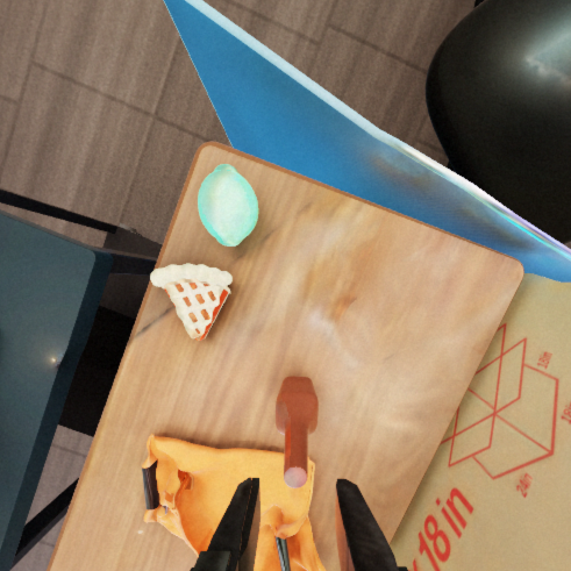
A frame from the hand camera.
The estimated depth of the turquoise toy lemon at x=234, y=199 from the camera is 18 cm.
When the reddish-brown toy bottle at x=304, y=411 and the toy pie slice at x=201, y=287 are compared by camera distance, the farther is the toy pie slice.
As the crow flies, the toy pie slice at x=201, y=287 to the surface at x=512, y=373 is 29 cm.
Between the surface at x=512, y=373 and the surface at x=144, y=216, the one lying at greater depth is the surface at x=144, y=216.
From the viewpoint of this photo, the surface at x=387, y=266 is 21 cm away.
